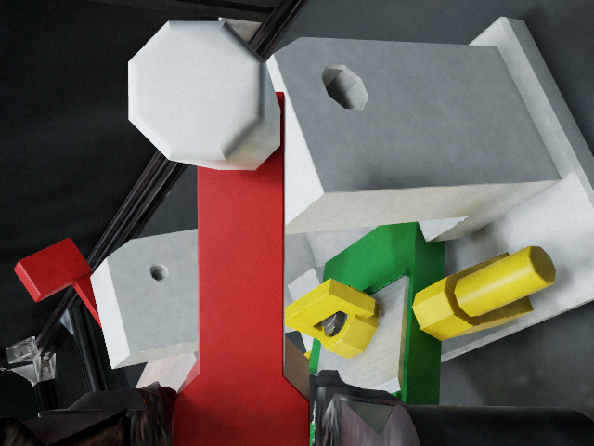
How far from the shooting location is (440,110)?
0.762ft

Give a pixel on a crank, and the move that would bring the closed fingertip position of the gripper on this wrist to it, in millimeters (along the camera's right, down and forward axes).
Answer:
(200,102), offset (0, -52, -67)

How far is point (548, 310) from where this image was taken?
265mm

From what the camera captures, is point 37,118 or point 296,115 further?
point 37,118

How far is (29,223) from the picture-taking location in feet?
1.833

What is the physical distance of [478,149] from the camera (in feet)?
0.769

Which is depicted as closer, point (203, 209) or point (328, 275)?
point (203, 209)

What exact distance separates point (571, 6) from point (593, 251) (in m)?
0.097

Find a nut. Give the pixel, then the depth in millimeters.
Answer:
(297, 314), 275 millimeters

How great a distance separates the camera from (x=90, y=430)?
9.6 cm

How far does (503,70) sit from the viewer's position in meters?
0.269

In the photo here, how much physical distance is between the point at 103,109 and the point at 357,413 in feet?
1.303

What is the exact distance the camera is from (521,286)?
0.746 ft

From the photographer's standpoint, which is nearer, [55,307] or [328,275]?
[328,275]

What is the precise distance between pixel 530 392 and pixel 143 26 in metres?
0.289

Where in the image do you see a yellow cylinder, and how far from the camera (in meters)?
[527,280], 0.224 meters

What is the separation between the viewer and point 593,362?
0.269 meters

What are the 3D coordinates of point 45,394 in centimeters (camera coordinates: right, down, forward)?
(-29.8, 20.3, 80.3)

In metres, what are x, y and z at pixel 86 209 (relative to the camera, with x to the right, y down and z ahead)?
(-0.178, -0.011, 0.572)

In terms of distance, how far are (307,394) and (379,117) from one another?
10.8 centimetres
